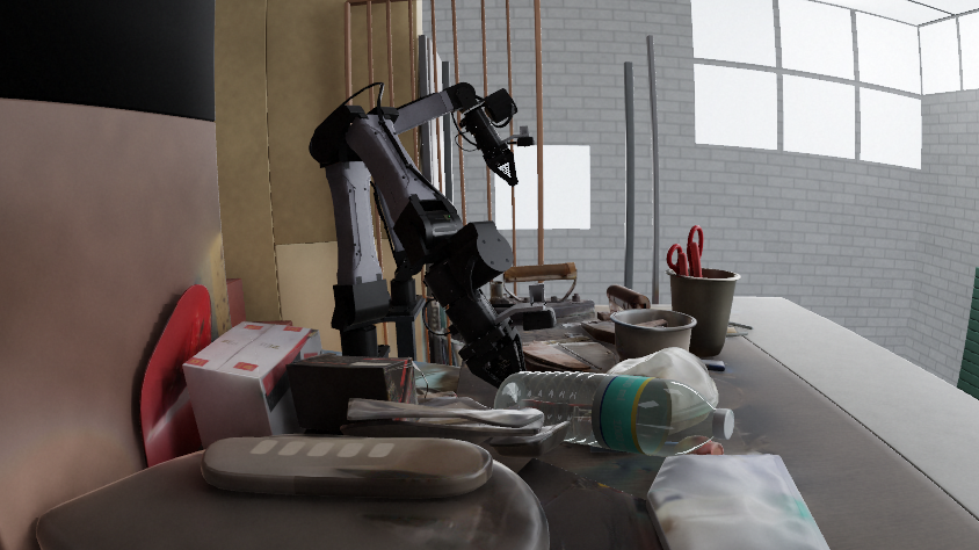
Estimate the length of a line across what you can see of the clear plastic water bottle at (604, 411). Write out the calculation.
Real span ≈ 8.0 cm
Endpoints: (600, 447), (609, 373)
Apparent span = √((609 − 600)² + (447 − 373)²) = 75 px
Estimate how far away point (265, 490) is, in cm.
40.1
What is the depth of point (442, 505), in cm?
39.6
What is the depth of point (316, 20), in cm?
200.3
